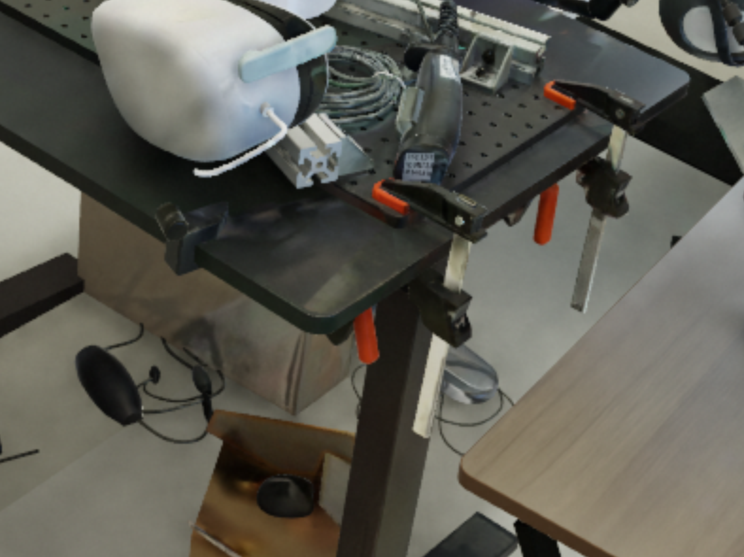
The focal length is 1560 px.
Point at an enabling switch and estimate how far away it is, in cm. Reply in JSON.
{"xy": [435, 146], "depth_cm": 132.6}
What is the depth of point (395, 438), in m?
1.613
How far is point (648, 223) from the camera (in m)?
2.803
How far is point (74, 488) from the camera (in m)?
2.059
